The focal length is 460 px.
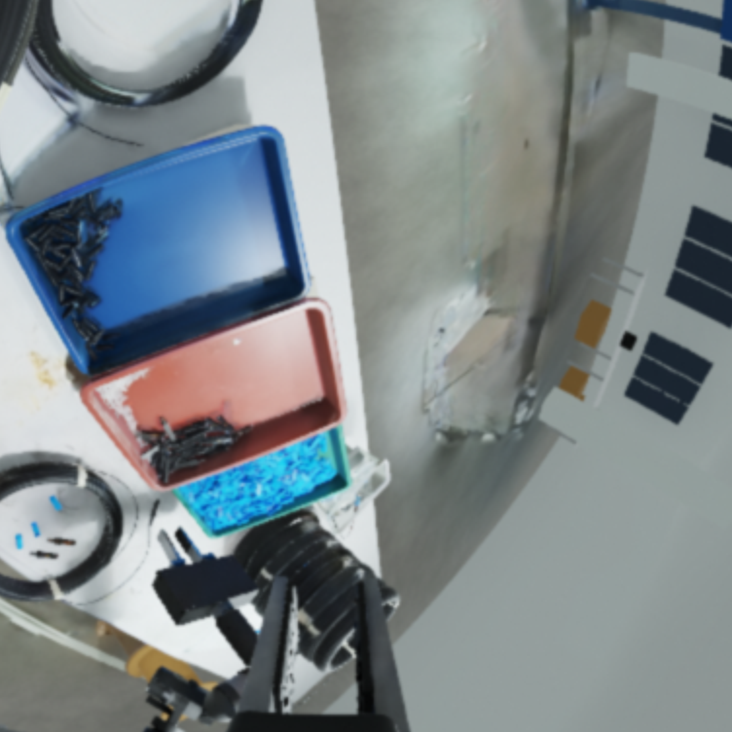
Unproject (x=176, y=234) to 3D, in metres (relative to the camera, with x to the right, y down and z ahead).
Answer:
(-0.219, -0.154, 0.485)

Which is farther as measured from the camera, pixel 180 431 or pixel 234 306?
pixel 180 431

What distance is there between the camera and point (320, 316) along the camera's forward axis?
60.4cm

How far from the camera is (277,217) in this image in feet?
1.726

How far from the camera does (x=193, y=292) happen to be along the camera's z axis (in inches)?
21.34

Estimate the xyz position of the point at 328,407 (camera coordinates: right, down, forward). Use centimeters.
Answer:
(-6.4, 7.1, 76.7)

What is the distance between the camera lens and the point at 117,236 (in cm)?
45.3

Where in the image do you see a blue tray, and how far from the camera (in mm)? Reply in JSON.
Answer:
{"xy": [178, 263], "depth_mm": 509}

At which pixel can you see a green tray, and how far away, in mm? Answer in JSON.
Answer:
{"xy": [339, 452], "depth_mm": 848}

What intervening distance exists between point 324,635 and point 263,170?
839 millimetres

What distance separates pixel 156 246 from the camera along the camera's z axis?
1.585 ft

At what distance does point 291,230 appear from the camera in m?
0.514

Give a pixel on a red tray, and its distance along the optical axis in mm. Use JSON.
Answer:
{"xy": [304, 402], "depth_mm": 762}

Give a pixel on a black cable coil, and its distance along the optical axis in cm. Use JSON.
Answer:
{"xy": [4, 6], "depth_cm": 10.1}

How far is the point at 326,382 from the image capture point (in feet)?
2.394

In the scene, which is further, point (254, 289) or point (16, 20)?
point (254, 289)

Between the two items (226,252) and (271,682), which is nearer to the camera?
(271,682)

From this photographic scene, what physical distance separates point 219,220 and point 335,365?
26.9 cm

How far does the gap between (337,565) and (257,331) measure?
564 mm

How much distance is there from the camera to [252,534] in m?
0.976

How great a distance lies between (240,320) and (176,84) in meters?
0.302
